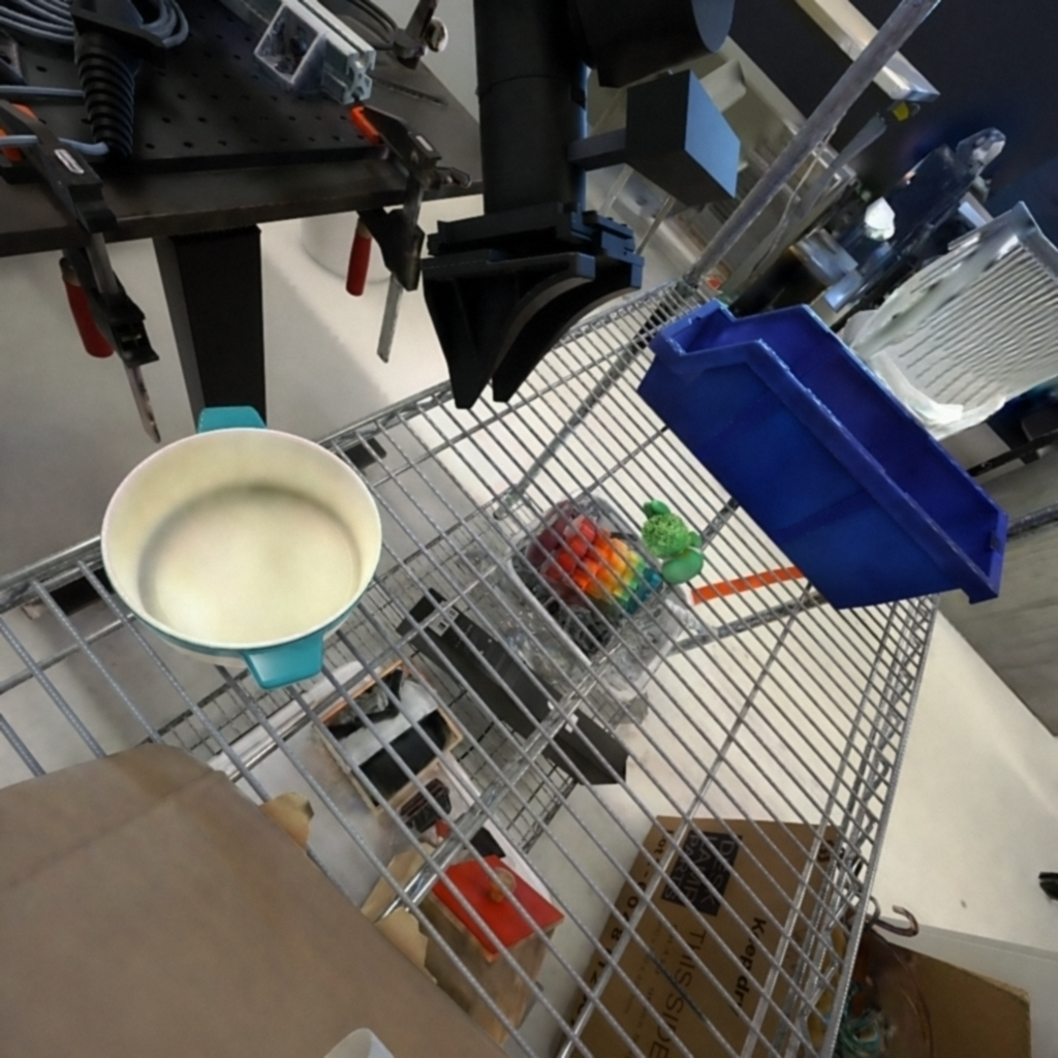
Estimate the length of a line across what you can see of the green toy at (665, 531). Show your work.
True size ≈ 7.8 cm
Opposite edges: (647, 502), (694, 577)
Size in the image = √((694 - 647)² + (577 - 502)²) = 89 px
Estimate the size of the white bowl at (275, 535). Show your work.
True size ≈ 12.7 cm
Opposite edges: (126, 477), (354, 608)
Size in the image = √((354 - 126)² + (608 - 477)²) = 263 px
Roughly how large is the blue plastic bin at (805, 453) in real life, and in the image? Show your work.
True size ≈ 35.6 cm
Opposite edges: (686, 316), (949, 590)
Size in the image = √((949 - 686)² + (590 - 316)²) = 380 px
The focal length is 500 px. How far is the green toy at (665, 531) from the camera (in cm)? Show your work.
Distance from the camera = focal length · true size / size in the image = 500 · 7.8 / 89 = 43.8 cm
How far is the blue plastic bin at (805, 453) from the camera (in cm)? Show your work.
Distance from the camera = focal length · true size / size in the image = 500 · 35.6 / 380 = 46.8 cm
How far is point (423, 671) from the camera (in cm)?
102.6
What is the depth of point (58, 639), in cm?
80.2
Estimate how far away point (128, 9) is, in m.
0.36
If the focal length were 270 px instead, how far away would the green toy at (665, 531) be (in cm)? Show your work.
Distance from the camera = focal length · true size / size in the image = 270 · 7.8 / 89 = 23.7 cm
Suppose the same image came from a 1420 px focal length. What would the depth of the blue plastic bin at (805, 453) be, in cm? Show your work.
Distance from the camera = focal length · true size / size in the image = 1420 · 35.6 / 380 = 133.0 cm
